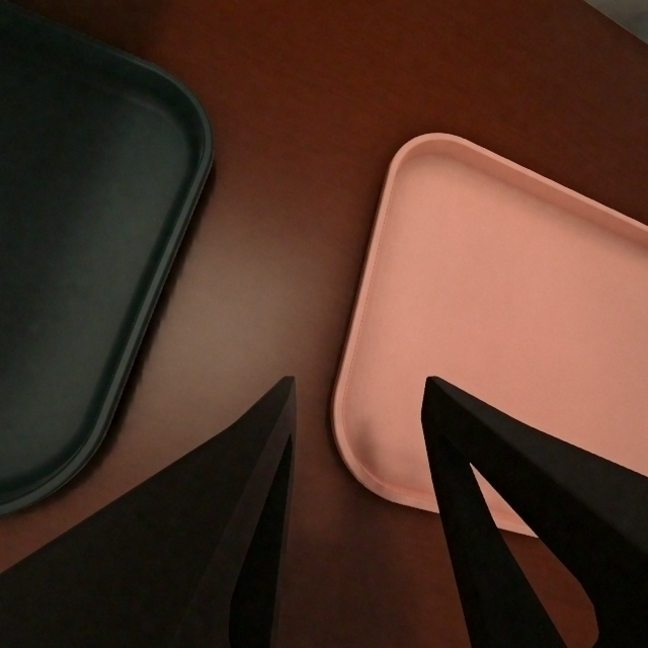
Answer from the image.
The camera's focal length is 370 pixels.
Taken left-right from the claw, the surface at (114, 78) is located 9.4 cm to the left.
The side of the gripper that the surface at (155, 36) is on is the left.
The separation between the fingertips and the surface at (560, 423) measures 13.3 cm.
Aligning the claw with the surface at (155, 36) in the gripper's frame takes 8.5 cm to the left and 9.8 cm up.
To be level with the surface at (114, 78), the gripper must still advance 10.2 cm.
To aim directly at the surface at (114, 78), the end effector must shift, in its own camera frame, up.
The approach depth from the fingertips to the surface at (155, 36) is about 12.9 cm.
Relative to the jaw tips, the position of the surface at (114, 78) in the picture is higher.
